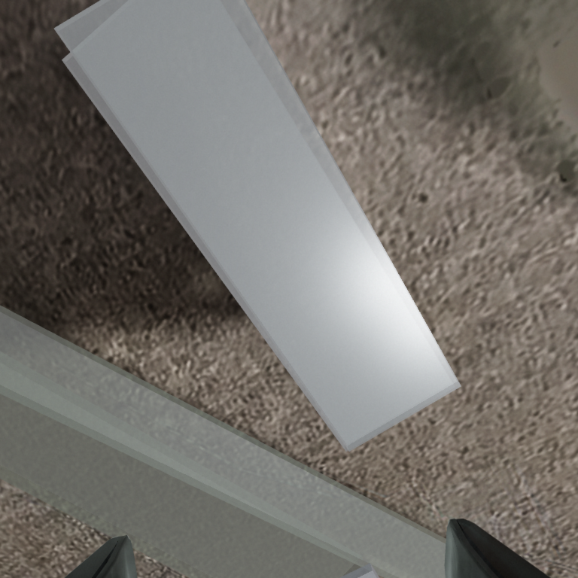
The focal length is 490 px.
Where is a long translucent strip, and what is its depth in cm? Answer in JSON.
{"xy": [49, 388], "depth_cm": 14.8}
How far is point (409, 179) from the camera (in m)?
0.15
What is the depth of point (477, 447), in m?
0.18
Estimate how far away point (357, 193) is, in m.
0.15
